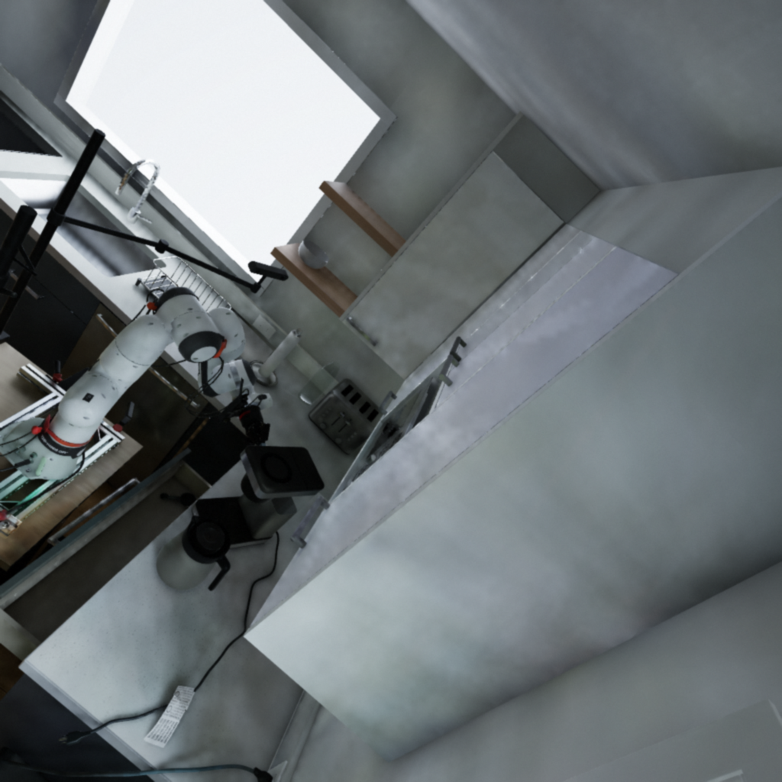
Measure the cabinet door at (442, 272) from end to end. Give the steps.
Real span ≈ 90.9 cm
Opposite edges: (369, 347), (527, 187)
Span in pixels = √((527 − 369)² + (347 − 187)²) = 225 px
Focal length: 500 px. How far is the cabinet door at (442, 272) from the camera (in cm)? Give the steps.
Depth = focal length × real span ÷ span in pixels = 500 × 90.9 ÷ 225 = 202.0 cm
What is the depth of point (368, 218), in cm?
216.1
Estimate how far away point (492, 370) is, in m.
0.972
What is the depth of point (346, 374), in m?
2.678
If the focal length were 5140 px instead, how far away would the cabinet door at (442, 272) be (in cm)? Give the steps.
Depth = focal length × real span ÷ span in pixels = 5140 × 90.9 ÷ 225 = 2076.6 cm
